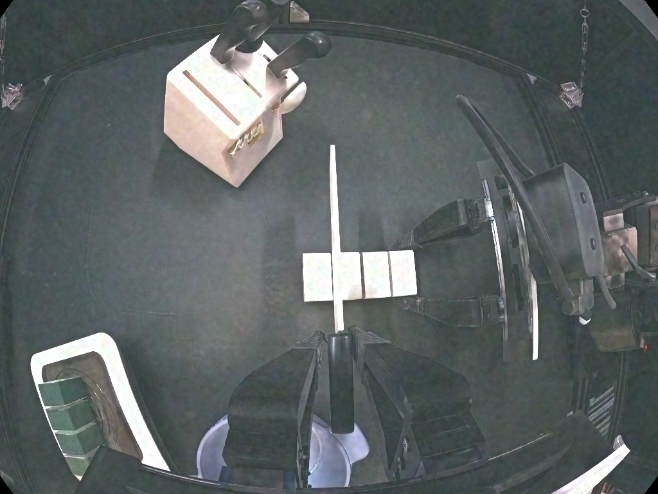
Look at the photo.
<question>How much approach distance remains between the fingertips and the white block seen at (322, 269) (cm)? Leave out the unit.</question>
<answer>7.5</answer>
